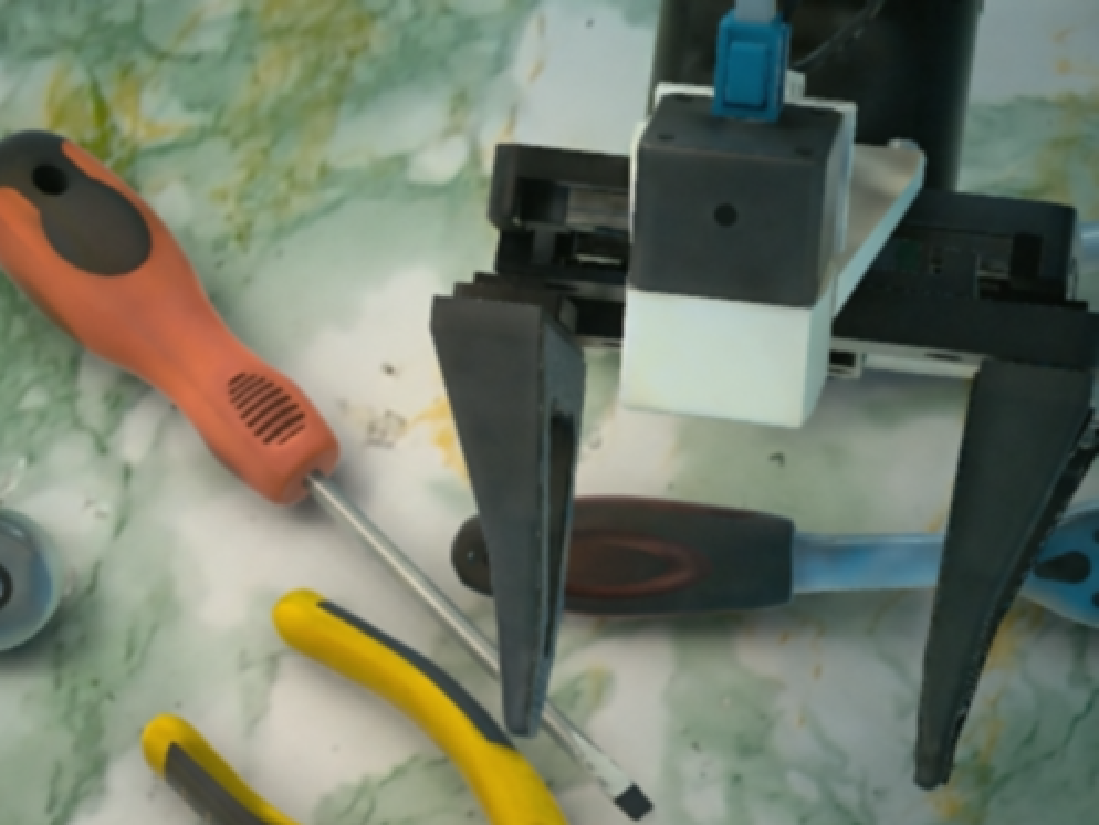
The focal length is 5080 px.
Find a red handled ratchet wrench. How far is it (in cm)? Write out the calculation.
Position in the image: (748, 571)
Opposite edges: (754, 511), (754, 609)
Apparent span = 609 − 511 = 98 px
True span ≈ 2.0 cm
Depth = focal length × true span / apparent span = 5080 × 2.0 / 98 = 103.7 cm
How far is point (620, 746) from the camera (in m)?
1.004
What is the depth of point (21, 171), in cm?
104.8
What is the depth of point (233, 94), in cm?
109.7
